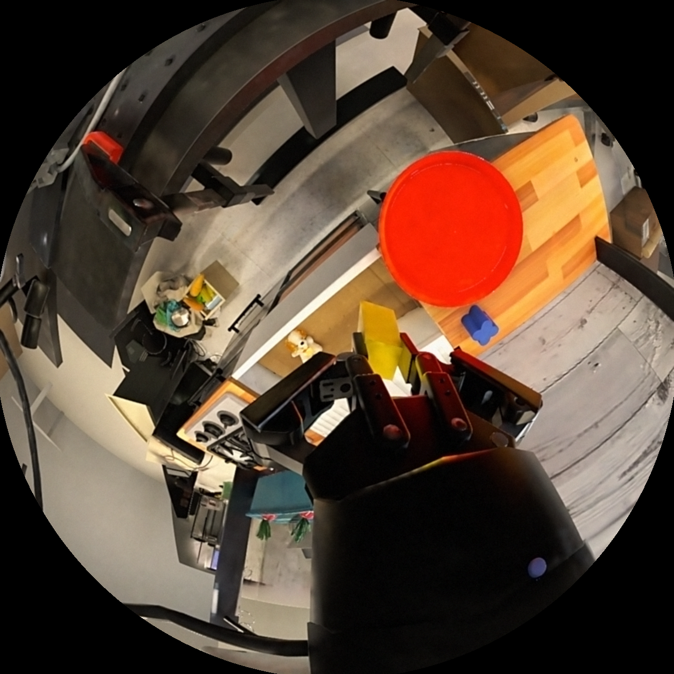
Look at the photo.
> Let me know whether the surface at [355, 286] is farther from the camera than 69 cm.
No.
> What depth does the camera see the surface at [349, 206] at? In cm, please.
Around 70.9 cm.
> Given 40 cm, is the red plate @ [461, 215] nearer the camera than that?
Yes.
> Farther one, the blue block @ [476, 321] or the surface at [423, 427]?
The blue block @ [476, 321].
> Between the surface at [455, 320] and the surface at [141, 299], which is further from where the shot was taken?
The surface at [141, 299].
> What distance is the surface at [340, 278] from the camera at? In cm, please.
Around 28.5 cm.
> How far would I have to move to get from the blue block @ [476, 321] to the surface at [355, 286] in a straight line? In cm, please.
Around 19.4 cm.
